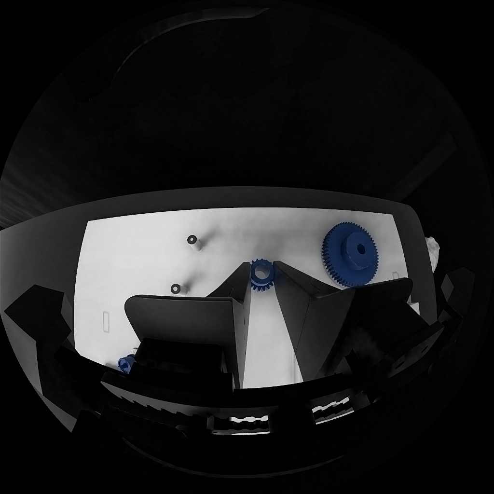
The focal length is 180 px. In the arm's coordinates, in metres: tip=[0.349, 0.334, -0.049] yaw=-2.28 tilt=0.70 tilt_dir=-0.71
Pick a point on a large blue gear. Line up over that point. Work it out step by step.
Large blue gear: at (351, 263)
Spot straight below the gripper: (255, 277)
Offset right in the picture ≈ 0.080 m
Offset up in the picture ≈ 0.003 m
Picture right, in the arm's axes = (cos(yaw), sin(yaw)) = (cos(-2.28), sin(-2.28)) = (-0.651, -0.759)
Picture up, in the arm's axes = (-sin(yaw), cos(yaw)) = (0.759, -0.651)
Move = offset right × picture right + offset up × picture up = 0.080 × (-0.651, -0.759) + 0.003 × (0.759, -0.651) = (-0.050, -0.063) m
New position = tip + move = (0.349, 0.334) + (-0.050, -0.063) = (0.299, 0.271) m
Distance to move = √((-0.050)² + (-0.063)²) = 0.080 m
Lined up before the move (within 0.02 m)? 0.080 ≥ 0.02, so no
